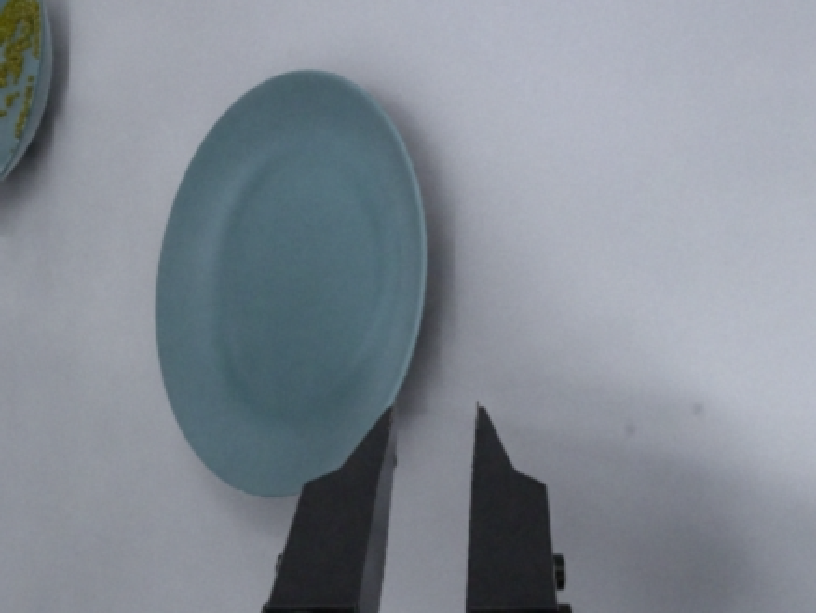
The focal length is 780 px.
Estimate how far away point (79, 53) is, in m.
0.539
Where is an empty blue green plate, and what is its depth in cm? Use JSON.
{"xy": [341, 291], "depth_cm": 33.5}
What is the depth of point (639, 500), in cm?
24.5
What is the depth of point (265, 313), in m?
0.366
